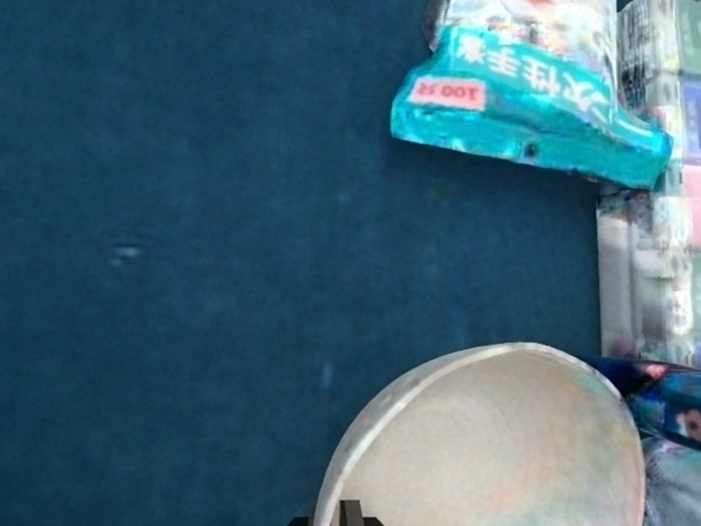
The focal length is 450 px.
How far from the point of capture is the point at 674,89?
0.285m

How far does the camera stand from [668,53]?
284 mm

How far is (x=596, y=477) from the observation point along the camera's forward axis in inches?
6.92

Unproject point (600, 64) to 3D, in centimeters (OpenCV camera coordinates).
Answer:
(13.4, -10.6, 24.3)

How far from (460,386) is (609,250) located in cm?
19.9

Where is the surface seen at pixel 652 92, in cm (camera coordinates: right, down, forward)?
(18.7, -10.7, 28.6)

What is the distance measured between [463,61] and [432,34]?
0.054 meters

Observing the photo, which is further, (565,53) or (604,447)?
(565,53)

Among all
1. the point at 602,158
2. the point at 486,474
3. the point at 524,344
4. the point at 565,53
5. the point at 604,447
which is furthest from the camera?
the point at 602,158

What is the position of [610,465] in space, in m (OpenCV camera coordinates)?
(0.093, 0.071, 0.171)

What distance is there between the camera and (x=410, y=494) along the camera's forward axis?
18.7 cm

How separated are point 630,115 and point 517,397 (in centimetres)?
20.5

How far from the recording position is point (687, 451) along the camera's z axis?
0.296 meters

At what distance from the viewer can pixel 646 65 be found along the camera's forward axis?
28.8 centimetres

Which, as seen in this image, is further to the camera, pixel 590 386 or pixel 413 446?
pixel 413 446

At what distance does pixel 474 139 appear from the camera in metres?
0.248

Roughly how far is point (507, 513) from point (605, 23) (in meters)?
0.257

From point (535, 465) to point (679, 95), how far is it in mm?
245

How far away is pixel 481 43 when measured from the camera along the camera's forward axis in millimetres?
234

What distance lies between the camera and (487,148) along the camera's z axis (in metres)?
0.252

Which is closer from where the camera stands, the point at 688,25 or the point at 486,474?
the point at 486,474

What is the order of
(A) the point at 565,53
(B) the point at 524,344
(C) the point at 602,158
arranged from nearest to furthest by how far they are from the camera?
(B) the point at 524,344, (A) the point at 565,53, (C) the point at 602,158

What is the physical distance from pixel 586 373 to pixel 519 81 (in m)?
0.157
